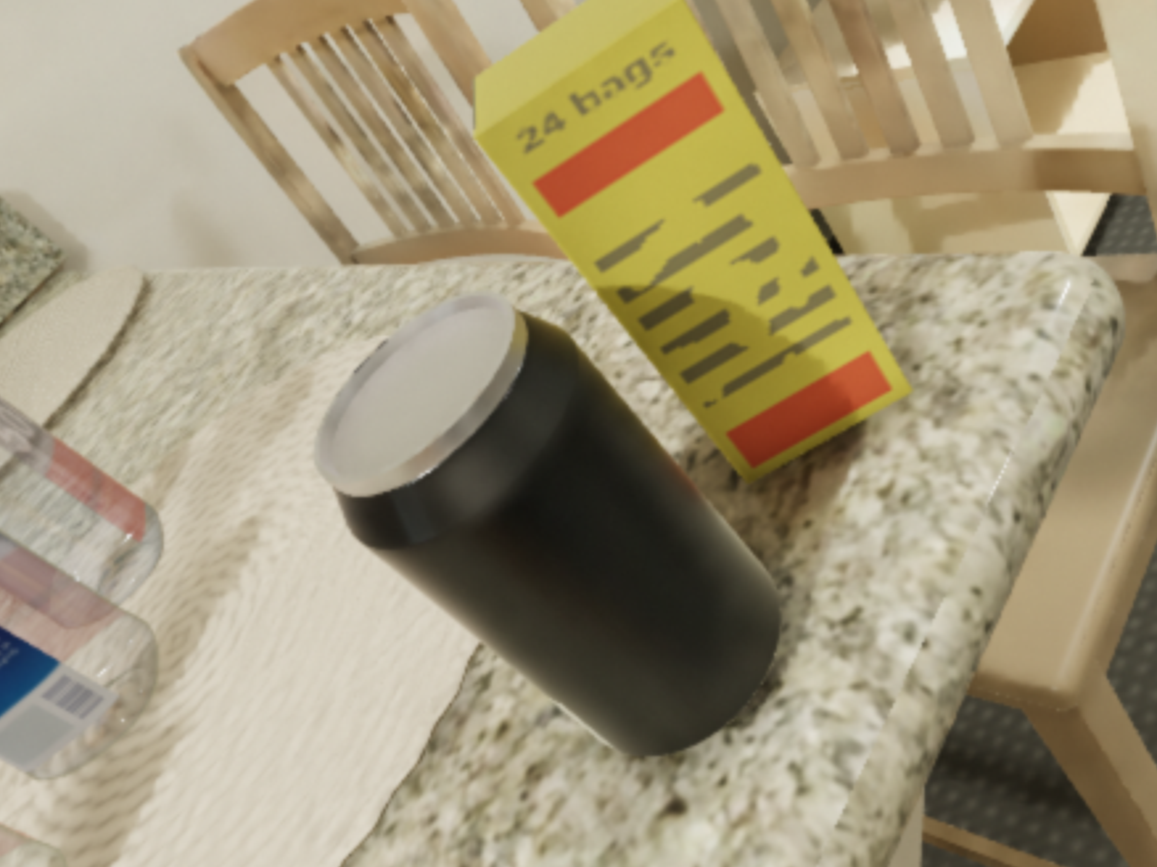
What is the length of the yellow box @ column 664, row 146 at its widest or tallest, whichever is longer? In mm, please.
approximately 146 millimeters
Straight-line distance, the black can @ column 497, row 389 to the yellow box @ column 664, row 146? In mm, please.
approximately 86 millimeters
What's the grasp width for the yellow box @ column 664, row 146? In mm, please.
approximately 60 millimeters
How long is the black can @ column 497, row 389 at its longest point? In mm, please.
approximately 127 millimeters
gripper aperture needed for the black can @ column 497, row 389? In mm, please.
approximately 62 millimeters
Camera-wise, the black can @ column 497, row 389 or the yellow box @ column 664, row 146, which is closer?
the black can
